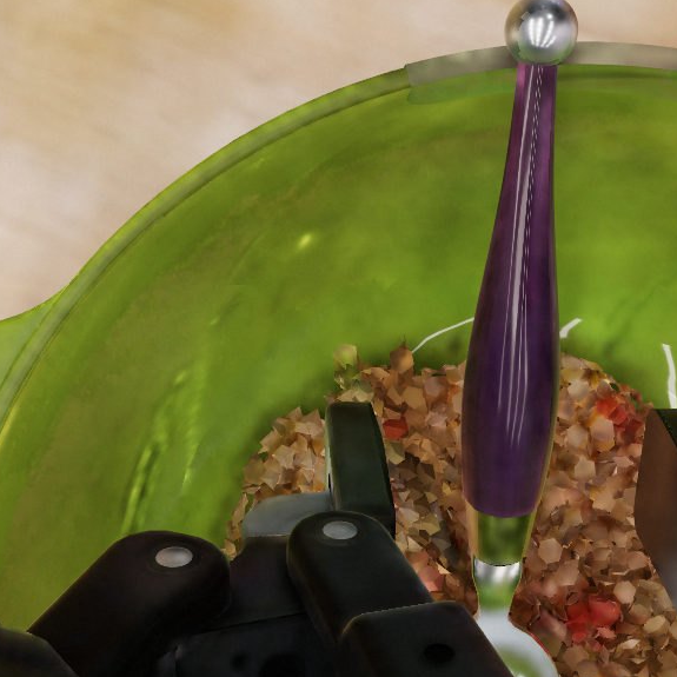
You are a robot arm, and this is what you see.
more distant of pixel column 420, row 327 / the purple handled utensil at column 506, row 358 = pixel column 420, row 327
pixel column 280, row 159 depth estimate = 165 millimeters
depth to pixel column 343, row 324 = 220 millimeters
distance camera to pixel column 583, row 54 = 152 millimeters
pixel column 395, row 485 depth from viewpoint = 223 millimeters
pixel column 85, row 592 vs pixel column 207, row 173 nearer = pixel column 85, row 592
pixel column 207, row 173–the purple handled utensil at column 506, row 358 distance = 55 millimeters
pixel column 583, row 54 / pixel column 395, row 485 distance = 104 millimeters
